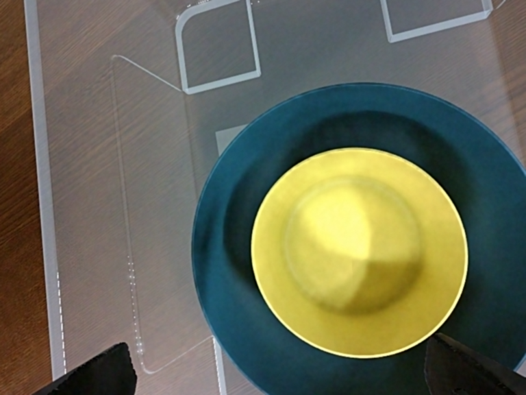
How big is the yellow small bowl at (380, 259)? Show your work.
Actual size: about 12.1 cm
Opposite edges: (261, 203), (457, 301)
Size in the image = sqrt((457 - 261)^2 + (301 - 203)^2) = 219 px
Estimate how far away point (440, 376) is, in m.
0.08
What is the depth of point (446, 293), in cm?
17.4
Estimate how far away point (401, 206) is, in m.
0.21
